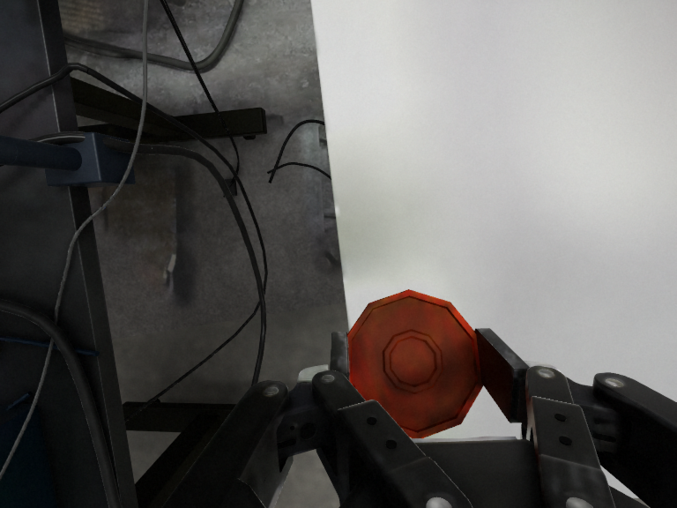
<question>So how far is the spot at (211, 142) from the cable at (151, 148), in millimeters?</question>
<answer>754 millimeters</answer>
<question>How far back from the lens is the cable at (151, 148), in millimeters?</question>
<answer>416 millimeters</answer>
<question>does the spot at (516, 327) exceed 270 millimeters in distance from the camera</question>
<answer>Yes</answer>
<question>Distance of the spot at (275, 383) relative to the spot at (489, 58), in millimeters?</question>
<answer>327 millimeters</answer>
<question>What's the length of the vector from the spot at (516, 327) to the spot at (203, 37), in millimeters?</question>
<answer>1178 millimeters</answer>
